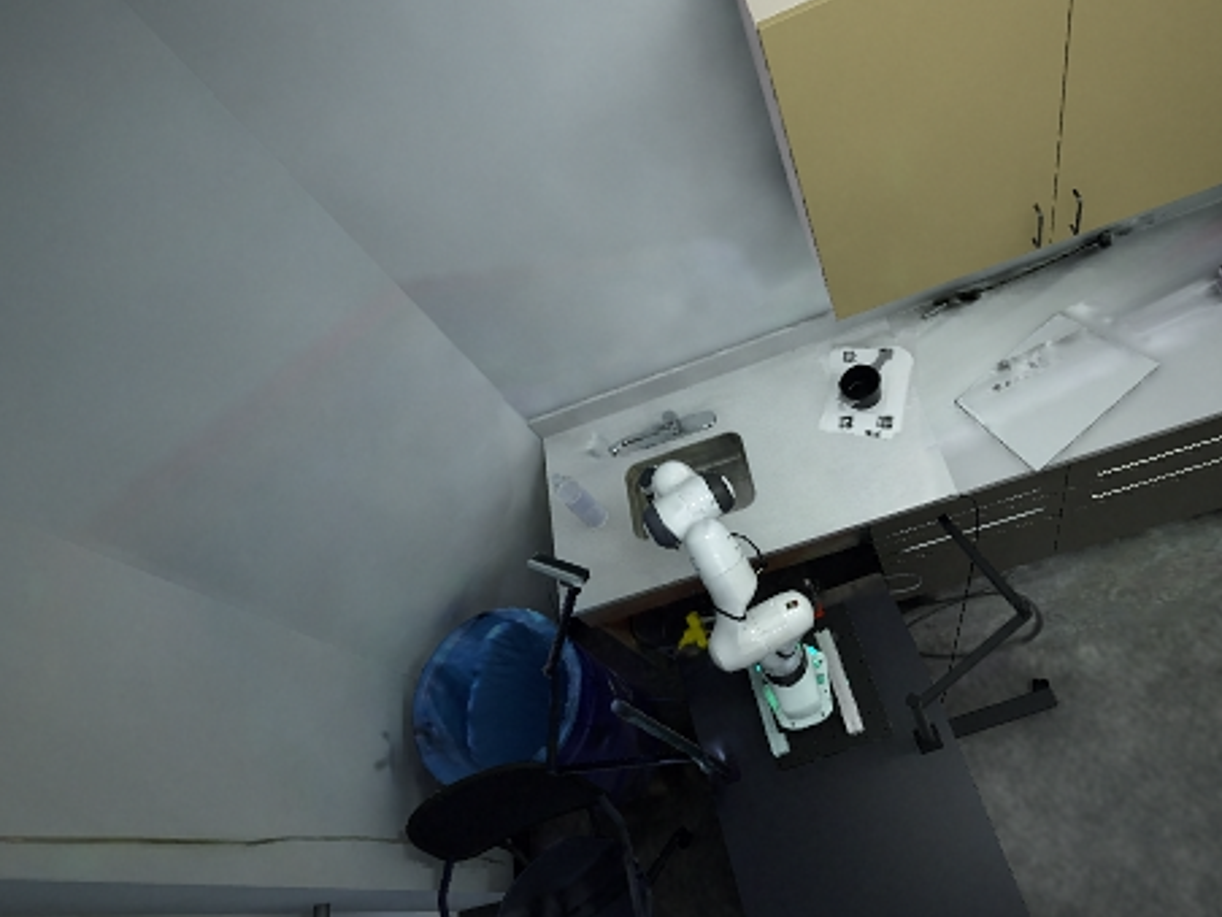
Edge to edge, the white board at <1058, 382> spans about 41 centimetres.
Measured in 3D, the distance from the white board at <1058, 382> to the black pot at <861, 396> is 52 centimetres.
